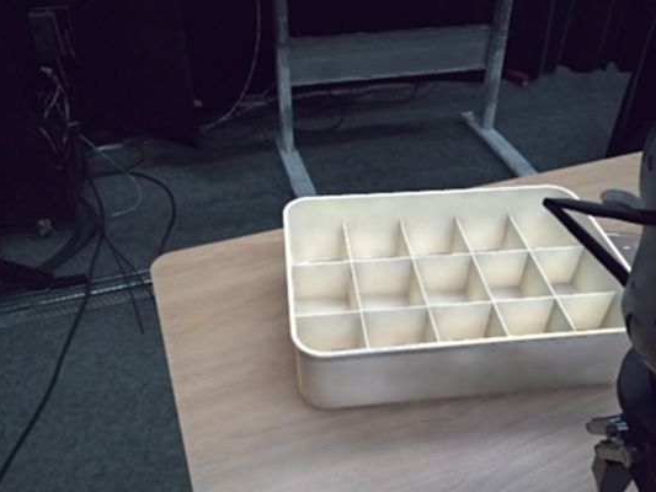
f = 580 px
the spot at pixel (291,376) depth estimate (meters):
0.49
the spot at pixel (399,143) depth estimate (meters):
2.08
farther from camera (the spot at pixel (497,481) vs the spot at pixel (175,172)):
spot at pixel (175,172)
the spot at pixel (315,321) depth (meters):
0.48
the spot at pixel (142,198) range from camera (meters):
1.79
camera depth of the spot at pixel (272,155) (meters):
2.00
